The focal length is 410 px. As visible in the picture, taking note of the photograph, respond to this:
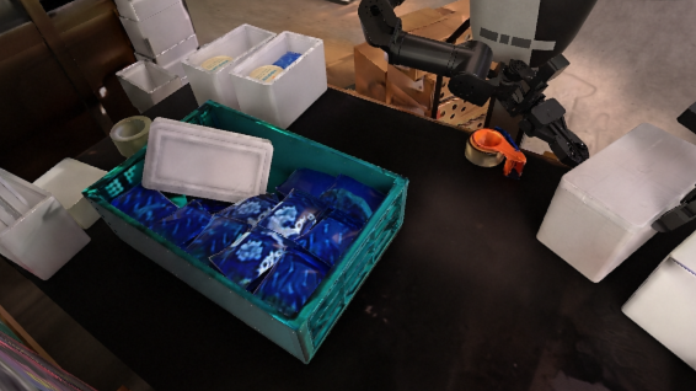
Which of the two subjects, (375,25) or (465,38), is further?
(465,38)

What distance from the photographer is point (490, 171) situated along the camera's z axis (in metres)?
1.112

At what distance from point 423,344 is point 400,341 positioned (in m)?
0.046

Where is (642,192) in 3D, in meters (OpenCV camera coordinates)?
(0.542, -0.006, 0.760)

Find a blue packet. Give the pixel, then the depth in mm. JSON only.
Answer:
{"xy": [357, 201], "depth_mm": 910}

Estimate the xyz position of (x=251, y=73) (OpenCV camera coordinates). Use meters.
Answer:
(-0.293, -0.370, 1.236)

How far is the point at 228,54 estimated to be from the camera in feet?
4.496

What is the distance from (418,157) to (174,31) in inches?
58.28

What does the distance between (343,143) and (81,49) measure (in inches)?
53.45

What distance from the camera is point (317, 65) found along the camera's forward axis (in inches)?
51.34

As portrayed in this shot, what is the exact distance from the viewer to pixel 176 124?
3.221 ft

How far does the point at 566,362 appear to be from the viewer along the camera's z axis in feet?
2.532

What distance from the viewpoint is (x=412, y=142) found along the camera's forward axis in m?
1.210

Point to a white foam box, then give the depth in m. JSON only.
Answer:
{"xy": [567, 237], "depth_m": 0.856}

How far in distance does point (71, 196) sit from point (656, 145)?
1.334 metres

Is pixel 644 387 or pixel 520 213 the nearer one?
pixel 644 387

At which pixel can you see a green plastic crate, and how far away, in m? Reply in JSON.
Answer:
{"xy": [242, 303], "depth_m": 0.741}

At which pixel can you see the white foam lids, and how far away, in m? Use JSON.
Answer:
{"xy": [231, 170], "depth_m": 0.985}

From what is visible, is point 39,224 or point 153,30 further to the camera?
point 153,30

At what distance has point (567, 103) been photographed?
102.38 inches

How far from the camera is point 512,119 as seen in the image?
144.2 cm
